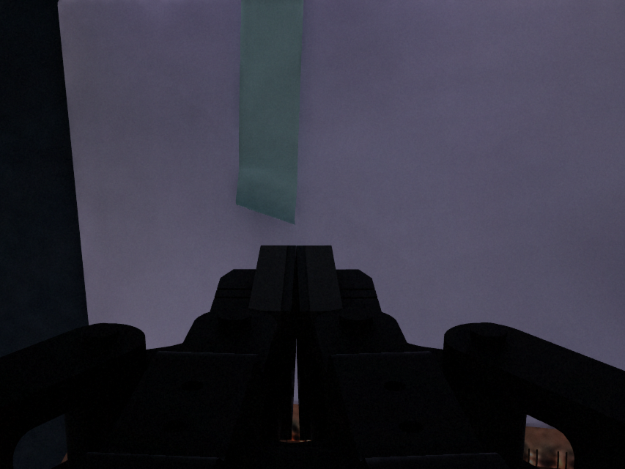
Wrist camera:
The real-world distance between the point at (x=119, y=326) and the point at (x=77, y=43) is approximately 17.1 centimetres.
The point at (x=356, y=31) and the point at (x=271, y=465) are 18.5 centimetres apart.
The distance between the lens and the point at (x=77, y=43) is 27.3 centimetres.
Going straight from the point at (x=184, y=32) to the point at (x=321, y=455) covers 19.6 centimetres.
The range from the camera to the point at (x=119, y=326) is 12.4 centimetres.
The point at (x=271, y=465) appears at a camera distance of 9.1 centimetres.
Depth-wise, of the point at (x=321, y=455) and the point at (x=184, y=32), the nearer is the point at (x=321, y=455).
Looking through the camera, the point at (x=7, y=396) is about 10.4 centimetres away.
